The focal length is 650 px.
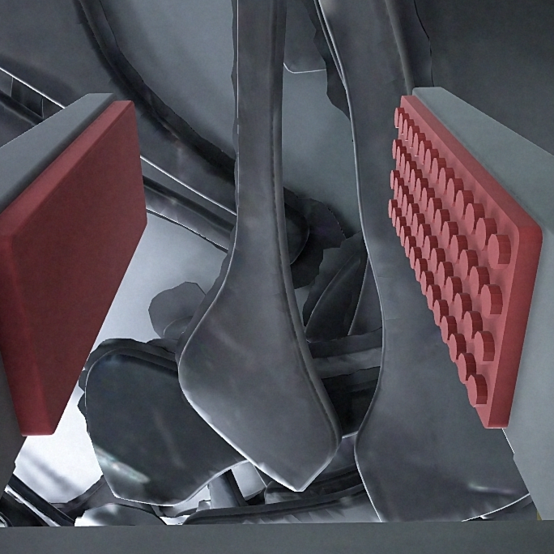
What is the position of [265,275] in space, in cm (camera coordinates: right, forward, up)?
(-0.4, 21.5, 0.0)

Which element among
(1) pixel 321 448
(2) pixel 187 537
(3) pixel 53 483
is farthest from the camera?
(3) pixel 53 483

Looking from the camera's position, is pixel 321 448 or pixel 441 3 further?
pixel 321 448

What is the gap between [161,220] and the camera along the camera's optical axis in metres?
0.34

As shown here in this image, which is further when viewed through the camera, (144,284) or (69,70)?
(144,284)

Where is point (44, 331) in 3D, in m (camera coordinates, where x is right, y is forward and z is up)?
(-0.022, 0.062, -0.005)

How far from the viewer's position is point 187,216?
0.968ft

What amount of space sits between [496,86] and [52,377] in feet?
0.50

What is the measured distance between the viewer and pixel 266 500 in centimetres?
31.6

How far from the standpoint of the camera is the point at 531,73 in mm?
170

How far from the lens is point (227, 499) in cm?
37.4

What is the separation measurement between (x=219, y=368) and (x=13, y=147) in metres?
0.18

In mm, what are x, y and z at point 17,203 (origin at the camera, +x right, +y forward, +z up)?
(-25, 62, 7)

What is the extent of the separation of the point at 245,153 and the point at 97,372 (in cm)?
16.4

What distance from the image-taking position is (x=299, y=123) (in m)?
0.29

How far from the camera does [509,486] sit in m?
0.22

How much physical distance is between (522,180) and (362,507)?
0.716 feet

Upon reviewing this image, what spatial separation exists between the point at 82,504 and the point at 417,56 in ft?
1.54

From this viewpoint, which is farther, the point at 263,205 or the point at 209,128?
the point at 209,128

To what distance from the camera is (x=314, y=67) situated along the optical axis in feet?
0.76

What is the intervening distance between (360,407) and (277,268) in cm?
7.3

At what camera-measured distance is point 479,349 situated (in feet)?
0.21

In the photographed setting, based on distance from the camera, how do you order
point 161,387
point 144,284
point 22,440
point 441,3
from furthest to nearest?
point 144,284, point 161,387, point 441,3, point 22,440
